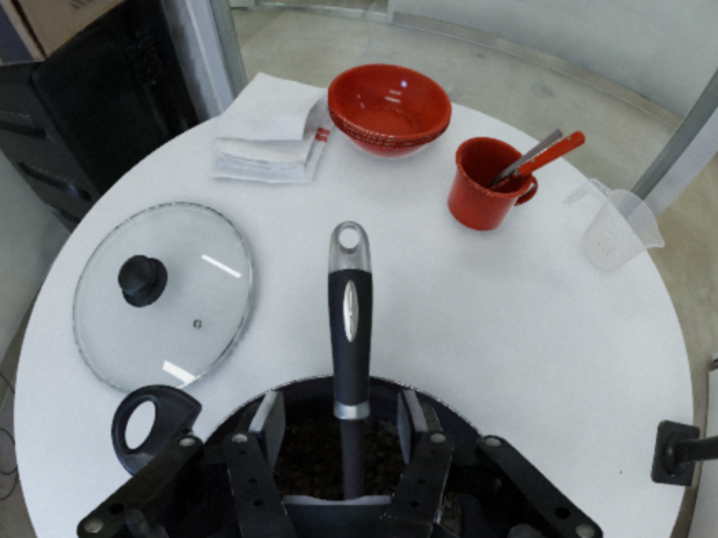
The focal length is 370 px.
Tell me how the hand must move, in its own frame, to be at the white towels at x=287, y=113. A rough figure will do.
Move 8 cm left, 23 cm up and 33 cm forward.

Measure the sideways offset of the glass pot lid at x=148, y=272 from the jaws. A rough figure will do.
It's 20 cm left.

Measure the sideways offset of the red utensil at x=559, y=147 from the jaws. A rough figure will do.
It's 22 cm right.

